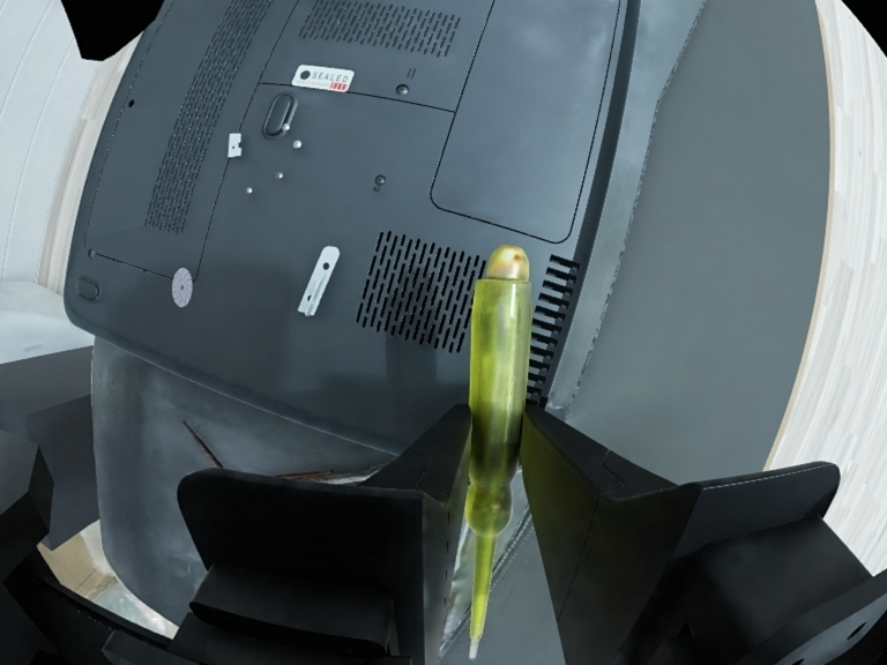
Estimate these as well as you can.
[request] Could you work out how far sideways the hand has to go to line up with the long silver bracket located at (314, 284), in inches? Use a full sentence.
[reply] For the fingers to line up with the long silver bracket located at (314, 284), the hand should shift 2.4 in left.
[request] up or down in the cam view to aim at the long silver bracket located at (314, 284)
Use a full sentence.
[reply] In my own camera frame, to point at the long silver bracket located at (314, 284) I have to go up.
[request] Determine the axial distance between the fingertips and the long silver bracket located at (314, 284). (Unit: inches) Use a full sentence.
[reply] Ignoring sideways offset, the long silver bracket located at (314, 284) is ahead of the fingertips along the approach axis by 1.6 in.
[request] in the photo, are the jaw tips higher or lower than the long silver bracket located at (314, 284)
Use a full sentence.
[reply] The jaw tips are lower in the photo.
